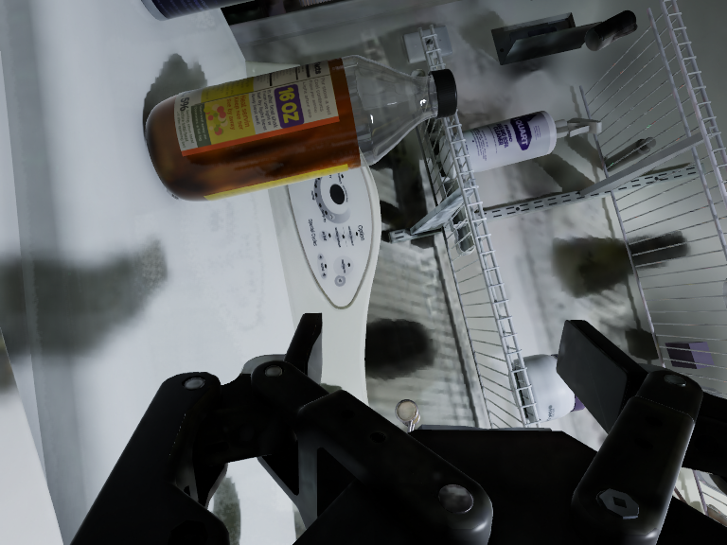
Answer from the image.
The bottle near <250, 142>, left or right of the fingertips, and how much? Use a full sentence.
I need to move sideways to line up with the bottle near <250, 142>, and the move is 96 mm left.
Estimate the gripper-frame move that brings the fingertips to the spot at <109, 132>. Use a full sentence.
The hand-frame displacement from the fingertips to the spot at <109, 132> is 155 mm left, 70 mm up and 69 mm forward.
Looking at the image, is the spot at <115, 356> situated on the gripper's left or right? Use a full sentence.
Relative to my fingers, the spot at <115, 356> is on my left.
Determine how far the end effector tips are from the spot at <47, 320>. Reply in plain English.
Straight-line range from the fingertips to the spot at <47, 320>: 159 mm.
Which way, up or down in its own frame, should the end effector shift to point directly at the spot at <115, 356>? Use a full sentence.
To aim directly at the spot at <115, 356>, the end effector must shift, in its own frame, down.
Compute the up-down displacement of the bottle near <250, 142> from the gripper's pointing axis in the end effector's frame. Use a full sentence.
Seen from the wrist camera, the bottle near <250, 142> sits off the gripper axis vertically, at 65 mm up.
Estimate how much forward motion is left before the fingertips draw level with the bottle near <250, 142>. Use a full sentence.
Along the tool axis, the bottle near <250, 142> sits beyond the tool tip by 108 mm.
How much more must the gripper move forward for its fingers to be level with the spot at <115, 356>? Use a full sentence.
For the fingertips to be even with the spot at <115, 356>, the arm must advance 8 mm.
